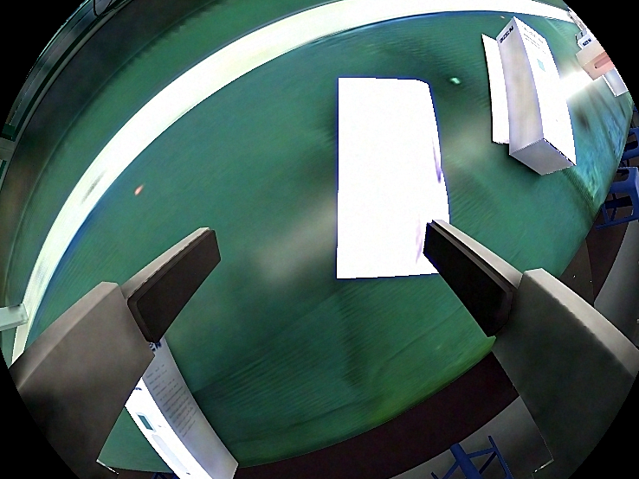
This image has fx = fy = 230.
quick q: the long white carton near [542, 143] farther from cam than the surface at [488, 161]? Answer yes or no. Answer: No.
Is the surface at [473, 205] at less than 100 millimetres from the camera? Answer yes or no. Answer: No.
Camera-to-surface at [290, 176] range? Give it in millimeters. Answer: 157 millimetres.
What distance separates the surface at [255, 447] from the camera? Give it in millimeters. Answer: 157 millimetres.
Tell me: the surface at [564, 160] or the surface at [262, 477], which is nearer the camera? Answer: The surface at [564, 160].
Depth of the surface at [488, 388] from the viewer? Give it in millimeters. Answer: 862 millimetres.
